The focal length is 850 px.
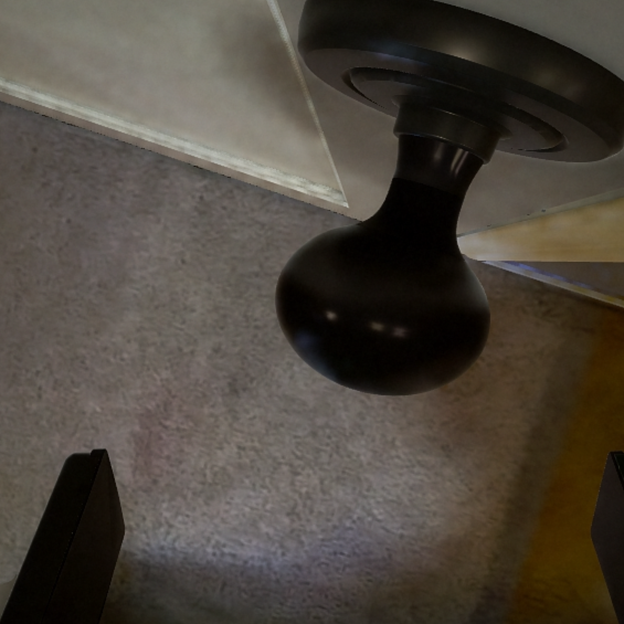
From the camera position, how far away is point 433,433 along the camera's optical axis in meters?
1.070

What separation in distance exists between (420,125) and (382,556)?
986mm

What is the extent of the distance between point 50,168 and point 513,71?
101.8 cm

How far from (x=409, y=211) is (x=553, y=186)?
0.133 m

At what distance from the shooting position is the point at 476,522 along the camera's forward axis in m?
1.073

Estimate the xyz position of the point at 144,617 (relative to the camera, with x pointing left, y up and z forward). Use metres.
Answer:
(0.218, -0.397, 1.109)

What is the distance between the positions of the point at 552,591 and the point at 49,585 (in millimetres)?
1060

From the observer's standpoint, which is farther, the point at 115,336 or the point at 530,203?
the point at 115,336

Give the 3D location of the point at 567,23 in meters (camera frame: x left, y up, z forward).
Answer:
(-0.038, 0.043, 0.127)

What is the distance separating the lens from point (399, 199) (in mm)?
168

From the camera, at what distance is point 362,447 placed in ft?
3.532

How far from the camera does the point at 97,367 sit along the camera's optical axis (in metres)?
1.092

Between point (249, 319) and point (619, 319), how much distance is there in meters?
0.463

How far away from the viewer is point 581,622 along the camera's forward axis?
1.072m

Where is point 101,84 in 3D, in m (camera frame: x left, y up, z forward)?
(0.143, 0.155, 0.589)

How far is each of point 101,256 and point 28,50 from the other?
567 mm

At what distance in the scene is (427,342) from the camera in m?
0.158

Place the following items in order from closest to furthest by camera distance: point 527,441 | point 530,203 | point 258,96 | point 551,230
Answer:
point 530,203
point 258,96
point 551,230
point 527,441

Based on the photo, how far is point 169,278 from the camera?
1079 millimetres

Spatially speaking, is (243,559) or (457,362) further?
(243,559)

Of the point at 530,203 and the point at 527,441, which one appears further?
the point at 527,441

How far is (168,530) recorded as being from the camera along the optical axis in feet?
3.608

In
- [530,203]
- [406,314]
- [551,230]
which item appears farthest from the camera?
[551,230]
